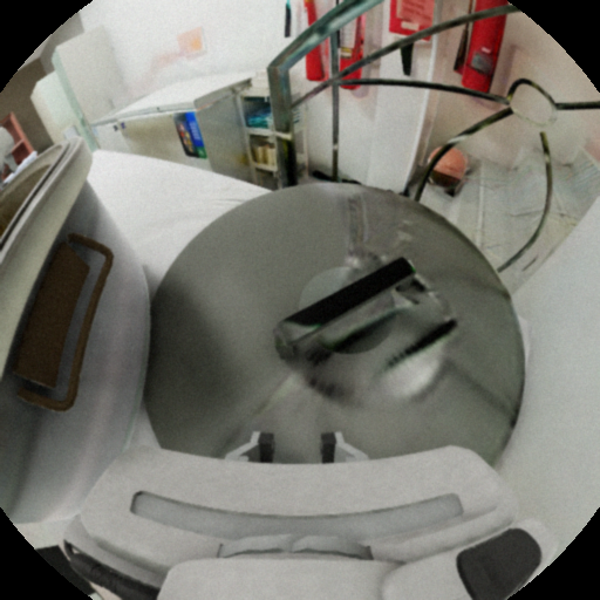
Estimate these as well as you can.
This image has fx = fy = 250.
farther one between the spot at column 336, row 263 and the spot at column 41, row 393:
The spot at column 336, row 263.
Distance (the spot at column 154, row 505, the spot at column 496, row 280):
38.2 centimetres.
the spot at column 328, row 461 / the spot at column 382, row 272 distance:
15.2 centimetres.
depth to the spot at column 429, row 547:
4.3 centimetres.
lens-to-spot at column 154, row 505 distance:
6.9 centimetres.
